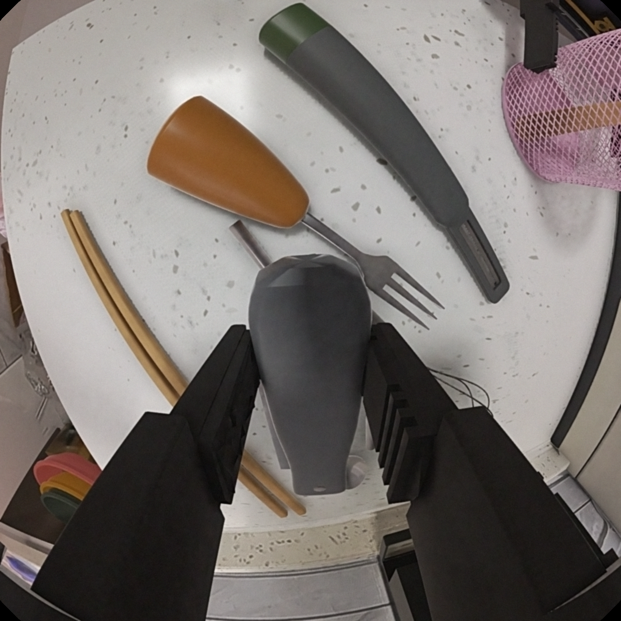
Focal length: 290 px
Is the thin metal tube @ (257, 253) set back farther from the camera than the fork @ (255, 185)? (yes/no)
Yes.
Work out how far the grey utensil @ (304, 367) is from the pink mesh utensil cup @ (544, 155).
0.154m.
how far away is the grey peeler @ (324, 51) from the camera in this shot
0.077m.
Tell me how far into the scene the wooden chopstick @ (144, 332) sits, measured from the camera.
0.121m.
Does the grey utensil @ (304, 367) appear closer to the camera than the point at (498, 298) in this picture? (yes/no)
Yes.
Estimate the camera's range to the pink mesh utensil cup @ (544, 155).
0.099m.
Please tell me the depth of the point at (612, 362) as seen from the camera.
0.154m.
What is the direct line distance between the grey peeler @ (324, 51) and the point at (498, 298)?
0.145m.
